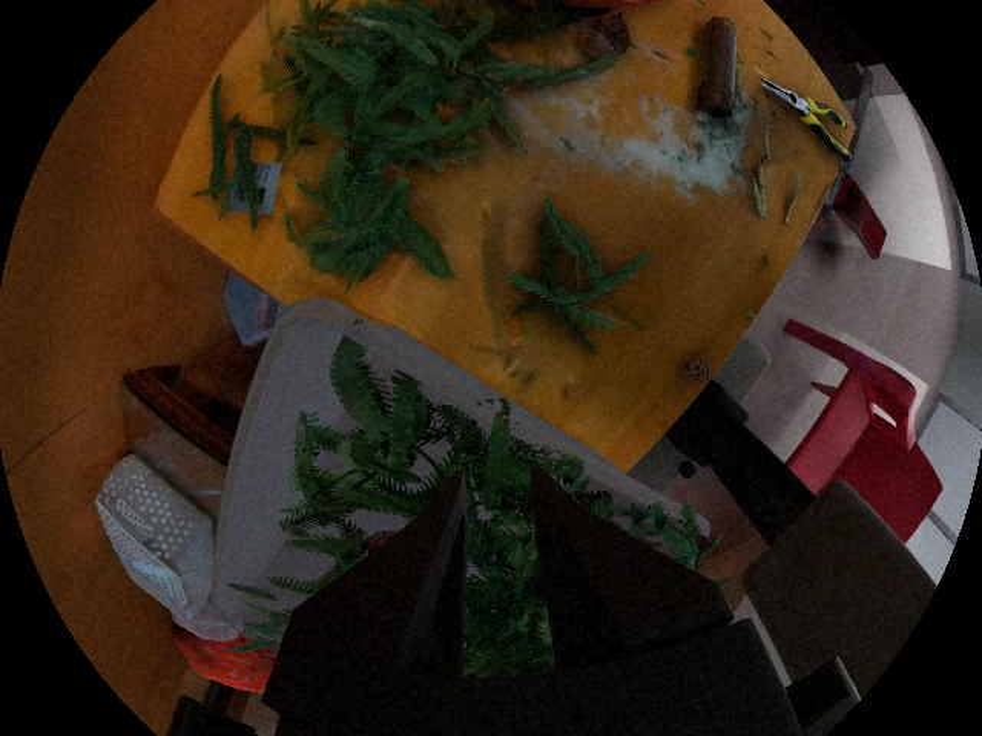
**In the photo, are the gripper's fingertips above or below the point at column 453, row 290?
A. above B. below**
B

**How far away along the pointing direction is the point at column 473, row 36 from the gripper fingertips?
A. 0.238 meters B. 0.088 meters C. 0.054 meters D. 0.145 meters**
D

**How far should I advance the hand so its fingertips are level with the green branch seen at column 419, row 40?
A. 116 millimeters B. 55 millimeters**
A

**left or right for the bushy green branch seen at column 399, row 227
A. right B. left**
B

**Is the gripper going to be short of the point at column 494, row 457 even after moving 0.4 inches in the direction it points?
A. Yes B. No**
A

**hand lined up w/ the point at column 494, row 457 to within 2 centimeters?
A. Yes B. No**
A

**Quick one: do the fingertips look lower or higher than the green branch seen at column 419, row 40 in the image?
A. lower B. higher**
A

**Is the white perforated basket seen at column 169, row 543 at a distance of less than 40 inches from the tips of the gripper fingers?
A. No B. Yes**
B

